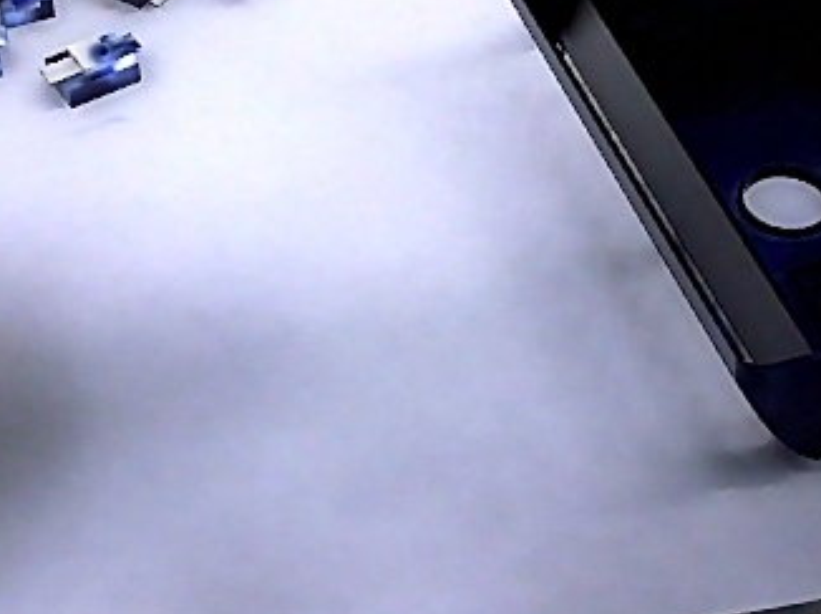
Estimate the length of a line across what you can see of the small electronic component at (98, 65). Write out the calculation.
Physical size ≈ 3.4 cm
Edges: (50, 85), (143, 48)
Size in pixels = √((143 − 50)² + (85 − 48)²) = 100 px
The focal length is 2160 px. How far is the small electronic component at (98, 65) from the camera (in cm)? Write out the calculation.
Depth = focal length × physical size ÷ size in pixels = 2160 × 3.4 ÷ 100 = 73.4 cm
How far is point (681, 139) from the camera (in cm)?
64.6
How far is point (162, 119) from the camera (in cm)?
71.3
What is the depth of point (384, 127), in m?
0.71
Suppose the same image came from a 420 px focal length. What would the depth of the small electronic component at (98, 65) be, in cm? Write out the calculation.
Depth = focal length × physical size ÷ size in pixels = 420 × 3.4 ÷ 100 = 14.3 cm
